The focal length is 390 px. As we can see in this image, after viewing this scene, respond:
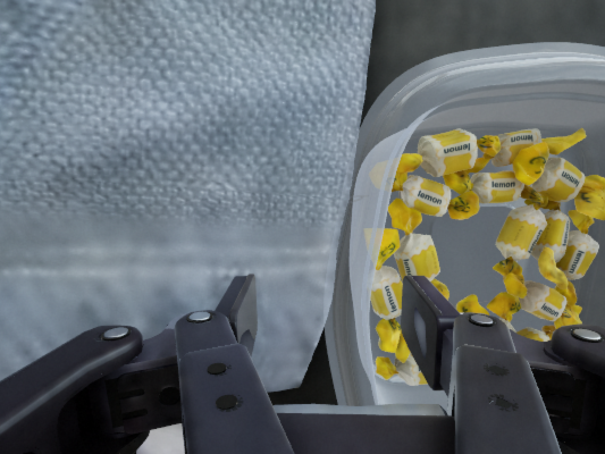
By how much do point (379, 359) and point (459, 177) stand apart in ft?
0.305

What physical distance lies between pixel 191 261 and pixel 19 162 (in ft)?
0.229

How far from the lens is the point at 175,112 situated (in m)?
0.145

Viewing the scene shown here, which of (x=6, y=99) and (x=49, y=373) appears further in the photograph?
(x=6, y=99)

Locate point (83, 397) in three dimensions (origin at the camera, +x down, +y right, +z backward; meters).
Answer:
(0.038, -0.048, -0.086)

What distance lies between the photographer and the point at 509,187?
179 mm

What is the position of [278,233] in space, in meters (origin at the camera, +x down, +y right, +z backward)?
(0.003, -0.010, -0.167)

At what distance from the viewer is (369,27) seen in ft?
0.523

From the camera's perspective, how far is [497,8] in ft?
0.584

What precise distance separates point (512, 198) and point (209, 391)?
6.71 inches

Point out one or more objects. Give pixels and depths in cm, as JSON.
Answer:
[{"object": "sweet", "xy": [413, 194], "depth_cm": 16.9}]

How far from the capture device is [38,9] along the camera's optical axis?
0.133m

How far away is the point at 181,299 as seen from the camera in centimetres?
16.2

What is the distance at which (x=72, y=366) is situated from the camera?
7.2cm

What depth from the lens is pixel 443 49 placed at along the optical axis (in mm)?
176

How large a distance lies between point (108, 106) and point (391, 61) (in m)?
0.117

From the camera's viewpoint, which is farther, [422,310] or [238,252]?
[238,252]

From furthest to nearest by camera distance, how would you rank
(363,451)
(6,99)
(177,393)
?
(6,99)
(177,393)
(363,451)
